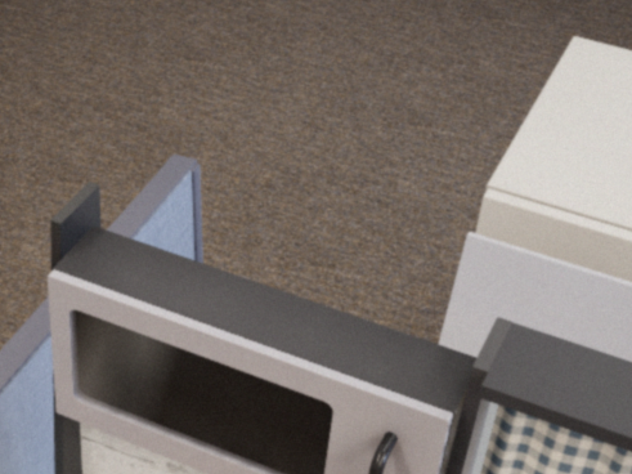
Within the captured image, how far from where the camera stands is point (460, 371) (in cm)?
89.2

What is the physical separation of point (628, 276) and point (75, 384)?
0.80m

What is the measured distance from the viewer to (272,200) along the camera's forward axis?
9.024ft

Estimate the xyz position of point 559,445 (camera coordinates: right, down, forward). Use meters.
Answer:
(0.172, 0.147, 0.901)

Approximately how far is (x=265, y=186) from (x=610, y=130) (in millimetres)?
1185

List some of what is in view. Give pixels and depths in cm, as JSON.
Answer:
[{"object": "microwave door", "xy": [352, 464], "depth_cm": 91.5}]

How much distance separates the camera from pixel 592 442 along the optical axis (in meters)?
0.89

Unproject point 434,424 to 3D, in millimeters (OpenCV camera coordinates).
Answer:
(80, 127, 860)

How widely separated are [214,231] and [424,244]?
441 millimetres

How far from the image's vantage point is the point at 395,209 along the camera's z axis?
276.3cm

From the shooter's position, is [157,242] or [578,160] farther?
[578,160]

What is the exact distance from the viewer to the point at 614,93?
1.79 meters

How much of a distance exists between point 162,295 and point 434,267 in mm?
1725

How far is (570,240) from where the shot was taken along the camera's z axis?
156.5 cm

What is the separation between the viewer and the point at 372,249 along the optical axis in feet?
8.68

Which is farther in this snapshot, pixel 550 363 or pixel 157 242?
pixel 157 242

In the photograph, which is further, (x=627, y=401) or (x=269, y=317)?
(x=269, y=317)

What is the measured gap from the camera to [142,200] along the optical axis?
1.42m
